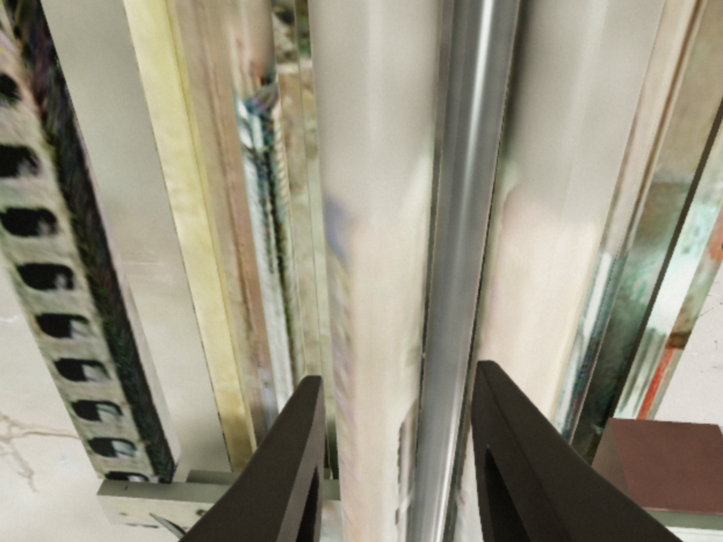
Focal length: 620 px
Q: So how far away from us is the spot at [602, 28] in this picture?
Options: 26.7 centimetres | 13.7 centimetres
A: 13.7 centimetres
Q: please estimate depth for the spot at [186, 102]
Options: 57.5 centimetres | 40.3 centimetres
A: 40.3 centimetres
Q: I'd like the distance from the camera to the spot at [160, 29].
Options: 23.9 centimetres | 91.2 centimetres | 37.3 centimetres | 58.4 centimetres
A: 37.3 centimetres
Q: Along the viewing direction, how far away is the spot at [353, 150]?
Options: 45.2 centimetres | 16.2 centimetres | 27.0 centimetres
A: 16.2 centimetres
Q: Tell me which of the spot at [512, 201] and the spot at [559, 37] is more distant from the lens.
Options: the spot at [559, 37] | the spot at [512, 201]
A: the spot at [512, 201]
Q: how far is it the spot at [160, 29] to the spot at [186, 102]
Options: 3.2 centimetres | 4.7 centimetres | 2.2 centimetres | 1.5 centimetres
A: 4.7 centimetres
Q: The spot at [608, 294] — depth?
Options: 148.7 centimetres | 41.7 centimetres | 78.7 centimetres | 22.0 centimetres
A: 41.7 centimetres
